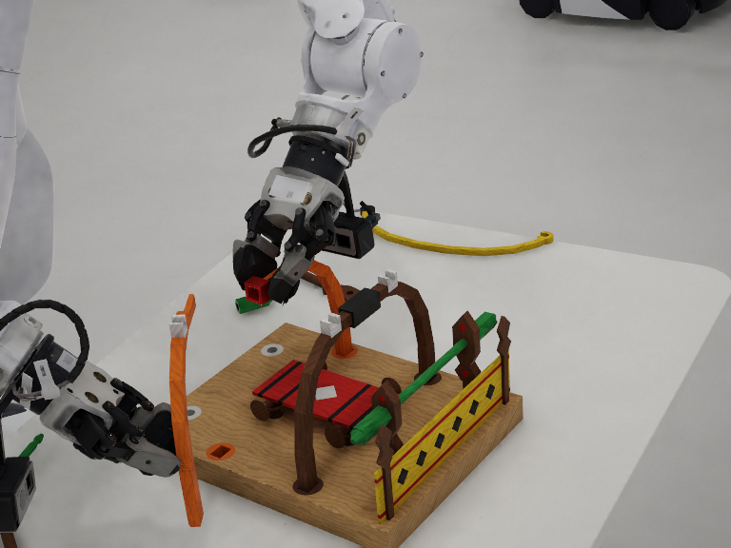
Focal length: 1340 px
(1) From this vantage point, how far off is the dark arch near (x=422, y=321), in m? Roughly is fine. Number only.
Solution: 1.3
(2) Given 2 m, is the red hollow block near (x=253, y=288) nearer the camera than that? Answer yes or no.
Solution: Yes
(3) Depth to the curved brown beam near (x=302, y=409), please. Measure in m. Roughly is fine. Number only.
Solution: 1.2
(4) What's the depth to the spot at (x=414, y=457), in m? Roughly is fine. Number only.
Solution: 1.2
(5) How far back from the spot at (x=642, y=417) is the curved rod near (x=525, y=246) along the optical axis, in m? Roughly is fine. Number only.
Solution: 0.3
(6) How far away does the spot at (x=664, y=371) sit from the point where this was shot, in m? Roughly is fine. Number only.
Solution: 1.4
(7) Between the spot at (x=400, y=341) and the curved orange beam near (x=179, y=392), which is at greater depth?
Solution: spot at (x=400, y=341)
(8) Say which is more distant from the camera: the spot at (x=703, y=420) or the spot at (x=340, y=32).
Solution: spot at (x=703, y=420)
